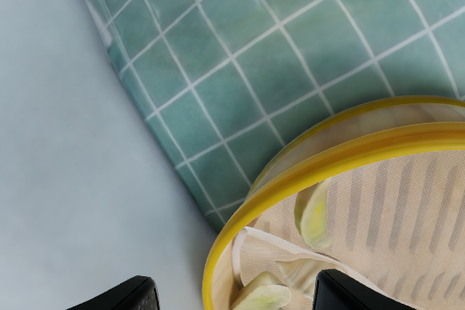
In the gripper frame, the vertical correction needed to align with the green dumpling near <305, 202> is 0.013 m up.
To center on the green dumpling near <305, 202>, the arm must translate right.
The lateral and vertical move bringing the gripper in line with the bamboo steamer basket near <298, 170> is 0.024 m right and 0.035 m up.
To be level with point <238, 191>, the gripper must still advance 0.142 m.
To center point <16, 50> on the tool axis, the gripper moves 0.166 m left and 0.110 m up.
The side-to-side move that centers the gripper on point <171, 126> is 0.054 m left.
